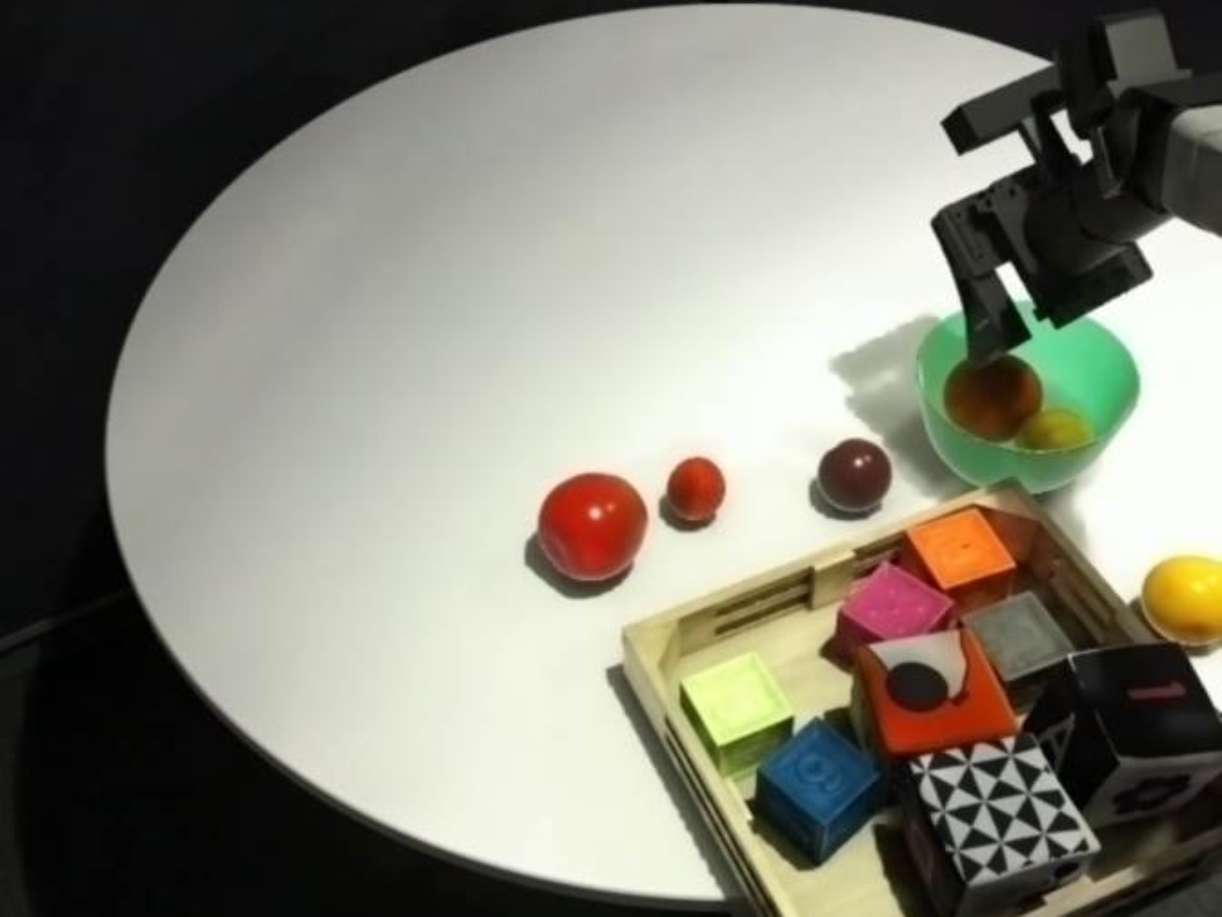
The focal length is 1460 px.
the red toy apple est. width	8 centimeters.
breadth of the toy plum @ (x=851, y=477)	5 centimeters.
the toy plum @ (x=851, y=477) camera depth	104 centimeters.
